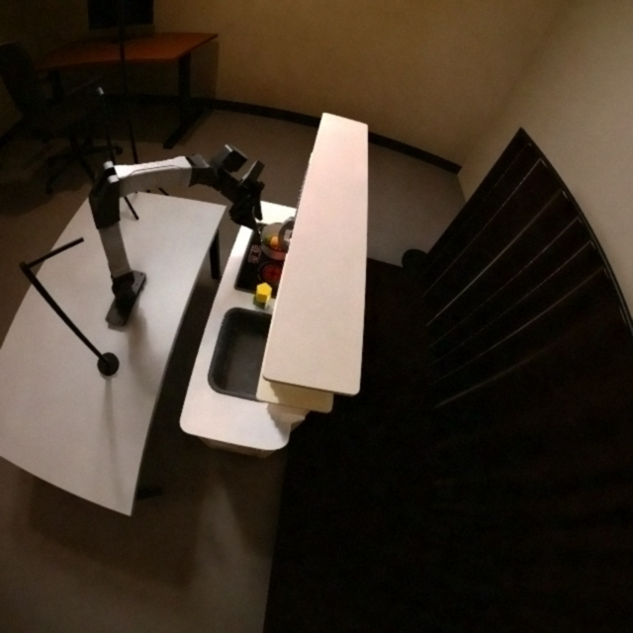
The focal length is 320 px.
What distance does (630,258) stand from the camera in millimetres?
877

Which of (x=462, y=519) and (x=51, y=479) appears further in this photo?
(x=462, y=519)

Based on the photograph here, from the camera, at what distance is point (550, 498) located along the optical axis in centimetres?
66.4

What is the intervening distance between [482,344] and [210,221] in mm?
1198

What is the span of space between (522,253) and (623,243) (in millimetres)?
578

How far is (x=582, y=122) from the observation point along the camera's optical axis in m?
1.111

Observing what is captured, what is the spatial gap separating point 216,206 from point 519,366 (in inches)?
50.07

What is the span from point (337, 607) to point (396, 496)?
0.560 metres

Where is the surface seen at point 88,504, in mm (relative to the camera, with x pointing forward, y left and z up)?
(899, 915, -756)

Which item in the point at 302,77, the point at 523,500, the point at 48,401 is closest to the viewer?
the point at 48,401

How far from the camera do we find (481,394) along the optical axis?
1100 mm

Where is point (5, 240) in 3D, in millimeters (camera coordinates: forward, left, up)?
(1303, 1966, 478)

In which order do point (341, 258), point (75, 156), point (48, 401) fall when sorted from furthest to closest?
point (75, 156) > point (48, 401) > point (341, 258)

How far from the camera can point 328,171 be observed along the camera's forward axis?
0.600 metres

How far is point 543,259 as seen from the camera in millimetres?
894

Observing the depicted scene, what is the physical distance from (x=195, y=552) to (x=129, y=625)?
1.638 ft

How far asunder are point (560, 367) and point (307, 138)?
7.735ft

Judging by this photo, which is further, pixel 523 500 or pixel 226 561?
pixel 226 561

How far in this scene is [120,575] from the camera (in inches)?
31.28

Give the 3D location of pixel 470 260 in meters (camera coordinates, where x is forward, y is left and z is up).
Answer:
(1.366, -0.719, 0.261)

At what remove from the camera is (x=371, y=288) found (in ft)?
5.579

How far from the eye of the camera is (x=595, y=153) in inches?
41.23

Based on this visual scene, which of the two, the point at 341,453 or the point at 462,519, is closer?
the point at 462,519
